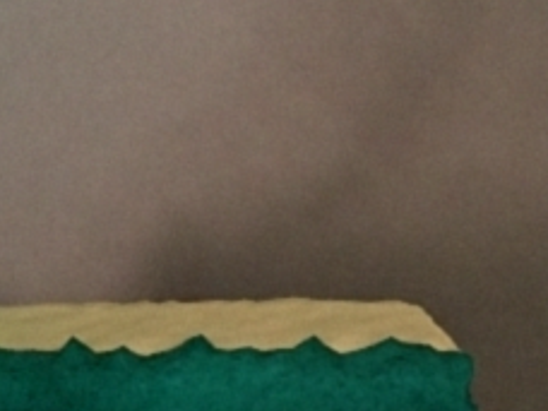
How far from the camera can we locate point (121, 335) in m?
0.14

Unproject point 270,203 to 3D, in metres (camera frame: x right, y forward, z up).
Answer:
(-0.001, 0.219, 0.000)

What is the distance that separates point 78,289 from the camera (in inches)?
8.68

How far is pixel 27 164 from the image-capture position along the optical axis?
0.22m

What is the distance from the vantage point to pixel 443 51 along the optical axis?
0.22m

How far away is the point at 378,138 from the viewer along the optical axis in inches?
8.57

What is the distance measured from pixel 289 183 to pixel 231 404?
0.306 ft

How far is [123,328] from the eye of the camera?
145 millimetres

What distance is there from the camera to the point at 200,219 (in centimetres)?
21.9

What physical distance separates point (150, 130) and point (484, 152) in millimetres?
61

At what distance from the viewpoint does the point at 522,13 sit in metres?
0.21

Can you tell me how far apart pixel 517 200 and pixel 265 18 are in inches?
2.25

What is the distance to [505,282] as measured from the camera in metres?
0.22

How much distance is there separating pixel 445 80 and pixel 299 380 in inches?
3.97

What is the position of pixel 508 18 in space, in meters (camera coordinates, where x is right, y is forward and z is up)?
(0.042, 0.215, 0.034)

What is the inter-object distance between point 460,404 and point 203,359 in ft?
0.09

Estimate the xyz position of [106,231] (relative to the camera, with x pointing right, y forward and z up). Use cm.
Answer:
(-3.1, 21.9, -0.5)
